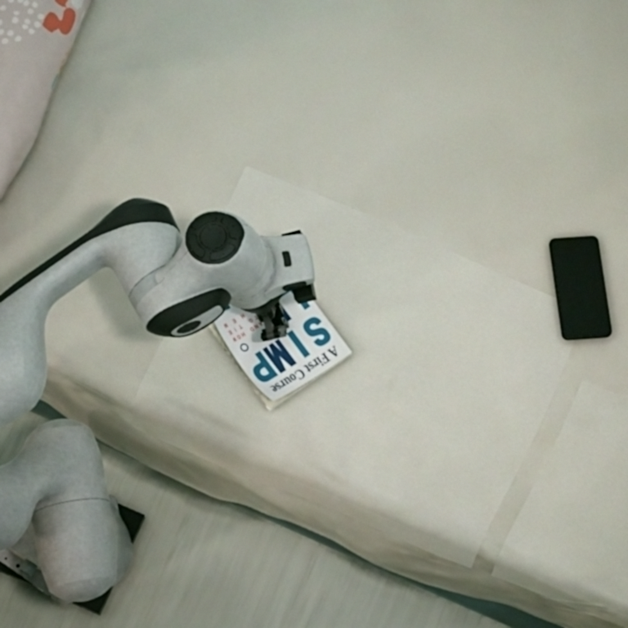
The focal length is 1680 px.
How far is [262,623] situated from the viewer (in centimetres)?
267.1

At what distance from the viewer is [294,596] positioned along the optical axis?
268.7cm

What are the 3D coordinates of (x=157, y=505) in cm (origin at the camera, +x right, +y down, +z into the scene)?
(-25.3, 31.0, 271.8)

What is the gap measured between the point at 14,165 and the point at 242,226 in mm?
488

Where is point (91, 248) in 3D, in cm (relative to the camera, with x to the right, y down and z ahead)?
(-27.4, -8.1, 207.3)

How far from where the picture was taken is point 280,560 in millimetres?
2704

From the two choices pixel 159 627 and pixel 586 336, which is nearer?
pixel 586 336

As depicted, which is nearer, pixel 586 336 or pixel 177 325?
pixel 177 325

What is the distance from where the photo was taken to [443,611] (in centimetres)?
269.5

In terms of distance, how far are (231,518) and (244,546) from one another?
0.051 metres

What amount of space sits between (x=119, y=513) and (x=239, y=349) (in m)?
0.506

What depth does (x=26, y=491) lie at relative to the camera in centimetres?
223.6

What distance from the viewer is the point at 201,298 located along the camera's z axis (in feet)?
6.684

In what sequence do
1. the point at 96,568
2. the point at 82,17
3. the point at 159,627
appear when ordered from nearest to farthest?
the point at 96,568 → the point at 82,17 → the point at 159,627

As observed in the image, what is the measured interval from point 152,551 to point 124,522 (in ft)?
0.220

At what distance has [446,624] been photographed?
268.9cm

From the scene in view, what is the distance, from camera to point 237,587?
8.813ft
